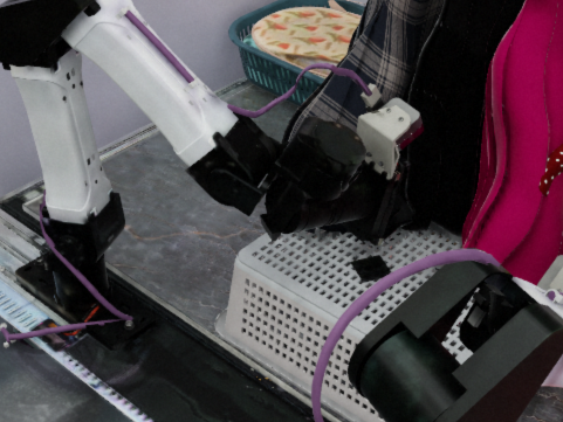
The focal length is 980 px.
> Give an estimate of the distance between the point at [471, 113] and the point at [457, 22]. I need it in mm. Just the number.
103
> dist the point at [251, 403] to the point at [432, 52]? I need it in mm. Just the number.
438
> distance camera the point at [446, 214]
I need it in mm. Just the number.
1110
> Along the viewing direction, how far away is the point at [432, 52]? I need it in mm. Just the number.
1071
